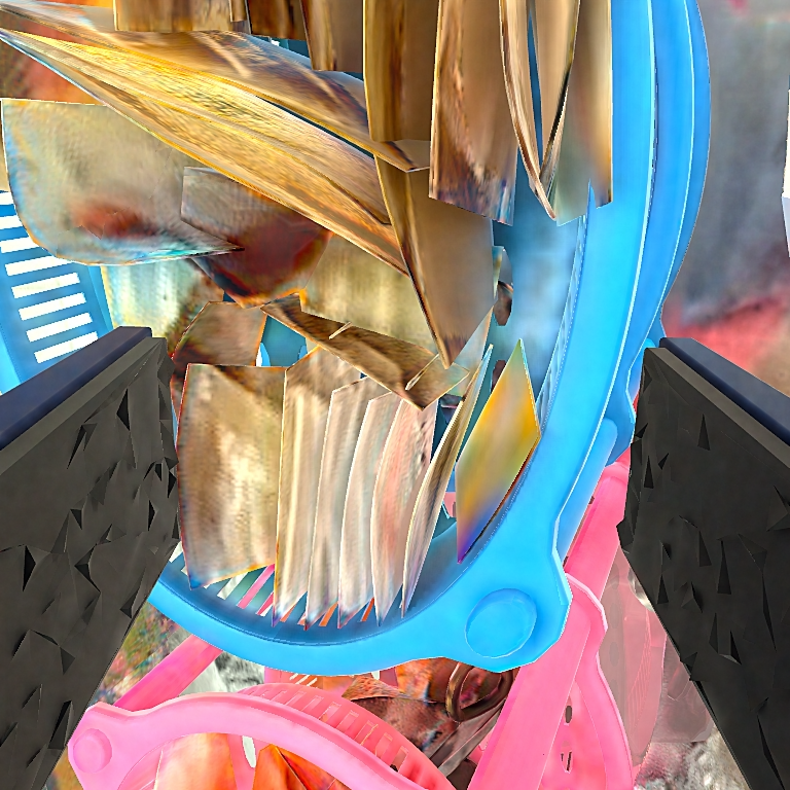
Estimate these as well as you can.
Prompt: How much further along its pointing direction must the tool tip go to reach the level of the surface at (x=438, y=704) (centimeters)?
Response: 25.9 centimeters

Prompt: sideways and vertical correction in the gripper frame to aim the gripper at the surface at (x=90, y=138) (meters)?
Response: 0.081 meters left, 0.034 meters up

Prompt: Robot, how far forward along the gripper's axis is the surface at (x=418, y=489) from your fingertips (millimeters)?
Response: 127 millimeters

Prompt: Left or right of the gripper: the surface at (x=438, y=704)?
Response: Right

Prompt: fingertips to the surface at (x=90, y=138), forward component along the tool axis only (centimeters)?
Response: 12.8 centimeters

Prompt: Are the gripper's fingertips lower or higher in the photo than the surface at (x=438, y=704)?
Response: Higher

